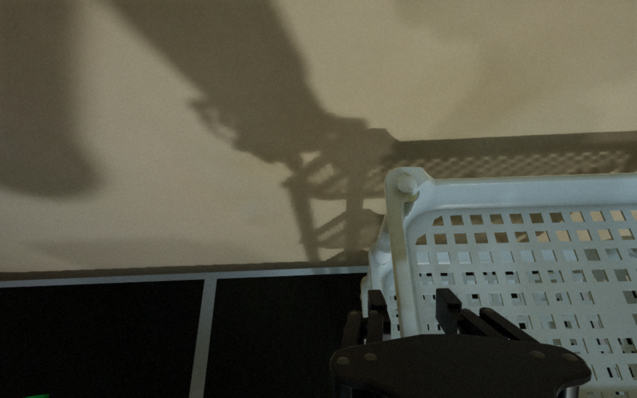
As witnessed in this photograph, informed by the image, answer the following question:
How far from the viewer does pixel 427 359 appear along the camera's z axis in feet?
0.393

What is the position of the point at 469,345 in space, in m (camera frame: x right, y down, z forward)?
(0.058, 0.056, 0.128)

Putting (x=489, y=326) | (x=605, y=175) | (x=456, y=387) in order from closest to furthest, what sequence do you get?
(x=456, y=387)
(x=489, y=326)
(x=605, y=175)

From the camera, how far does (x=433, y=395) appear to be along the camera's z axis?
102 millimetres

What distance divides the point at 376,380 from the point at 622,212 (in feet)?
0.785

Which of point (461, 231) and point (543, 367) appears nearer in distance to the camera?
point (543, 367)

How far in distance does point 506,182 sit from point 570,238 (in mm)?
59

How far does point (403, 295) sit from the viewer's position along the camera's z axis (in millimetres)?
183

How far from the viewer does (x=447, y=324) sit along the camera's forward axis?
0.561 ft

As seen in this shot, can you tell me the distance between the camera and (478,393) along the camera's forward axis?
0.103m

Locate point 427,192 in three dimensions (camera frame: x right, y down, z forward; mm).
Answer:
(74, -4, 227)

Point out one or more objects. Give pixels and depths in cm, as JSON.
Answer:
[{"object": "white basket", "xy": [447, 203], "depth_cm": 24.4}]

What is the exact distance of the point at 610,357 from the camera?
7.74 inches

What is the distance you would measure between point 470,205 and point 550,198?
0.183 feet

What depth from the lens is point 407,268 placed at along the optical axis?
0.189 meters

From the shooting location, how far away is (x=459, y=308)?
0.170m

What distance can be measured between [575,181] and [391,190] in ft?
0.429

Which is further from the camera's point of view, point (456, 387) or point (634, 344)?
point (634, 344)
